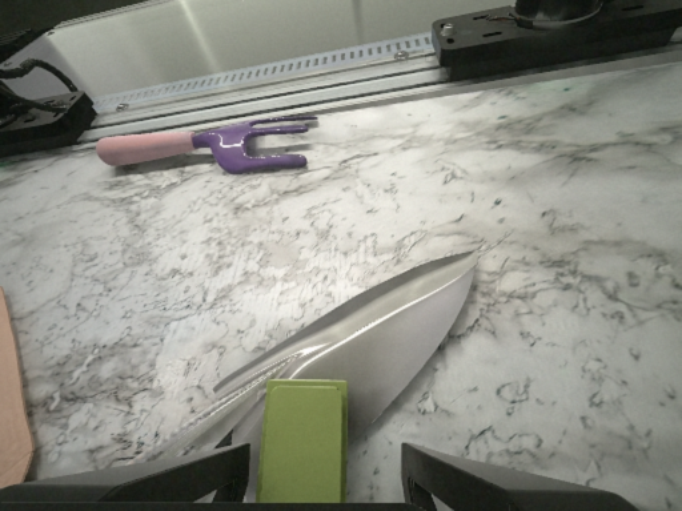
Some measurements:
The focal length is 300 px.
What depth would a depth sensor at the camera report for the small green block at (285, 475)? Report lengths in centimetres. Around 10.4 centimeters.
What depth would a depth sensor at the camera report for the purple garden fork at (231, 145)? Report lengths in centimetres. Around 26.6 centimeters.
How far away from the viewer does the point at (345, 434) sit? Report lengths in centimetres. Around 11.4 centimeters.
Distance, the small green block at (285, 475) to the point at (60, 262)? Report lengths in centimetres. Around 25.7 centimeters.
